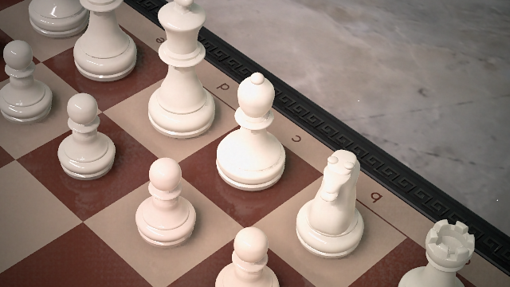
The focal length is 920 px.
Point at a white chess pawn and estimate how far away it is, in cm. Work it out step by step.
Pixel: (29, 92)
Endpoints: (25, 42), (25, 124)
Span in the image = 124 - 42 = 82 px
Real span ≈ 2.5 cm
Distance = focal length · real span / span in the image = 920 · 2.5 / 82 = 28.0 cm
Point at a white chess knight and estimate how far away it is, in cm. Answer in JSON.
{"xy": [327, 214], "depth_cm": 23.3}
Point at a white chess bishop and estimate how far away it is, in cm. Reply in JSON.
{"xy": [244, 151], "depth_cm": 25.3}
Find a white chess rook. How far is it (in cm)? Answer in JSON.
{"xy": [452, 241], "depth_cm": 21.8}
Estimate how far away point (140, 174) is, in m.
0.260
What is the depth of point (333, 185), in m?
0.225
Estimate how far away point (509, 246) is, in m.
0.250
